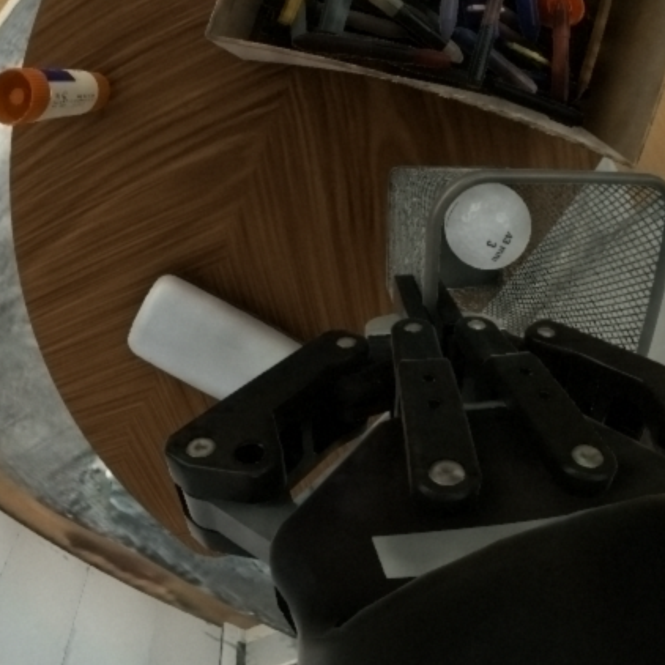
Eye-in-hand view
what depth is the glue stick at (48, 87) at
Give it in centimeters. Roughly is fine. 18 cm.
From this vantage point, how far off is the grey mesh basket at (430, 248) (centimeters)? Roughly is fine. 14 cm.
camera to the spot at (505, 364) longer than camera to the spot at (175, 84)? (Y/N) N.
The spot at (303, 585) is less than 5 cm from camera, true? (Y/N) N.
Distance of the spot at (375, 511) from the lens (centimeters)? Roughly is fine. 8 cm.
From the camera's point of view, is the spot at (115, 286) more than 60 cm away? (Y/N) N.
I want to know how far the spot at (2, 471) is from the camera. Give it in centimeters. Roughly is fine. 107 cm.
